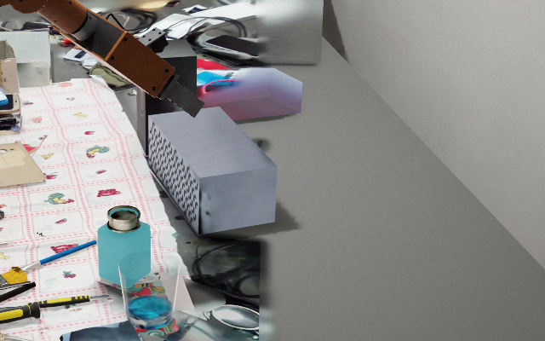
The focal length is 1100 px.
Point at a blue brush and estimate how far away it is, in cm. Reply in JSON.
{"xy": [29, 267], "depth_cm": 147.1}
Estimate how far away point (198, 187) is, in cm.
155.2
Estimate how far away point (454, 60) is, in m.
2.12
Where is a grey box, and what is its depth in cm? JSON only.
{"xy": [199, 173], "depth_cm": 155.6}
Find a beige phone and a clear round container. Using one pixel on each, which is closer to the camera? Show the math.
Beige phone: pixel (12, 107), depth ≈ 186.8 cm
Clear round container: pixel (147, 275), depth ≈ 140.1 cm
Compare the depths: 140.1 < 186.8
Answer: clear round container
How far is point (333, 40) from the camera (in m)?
2.80
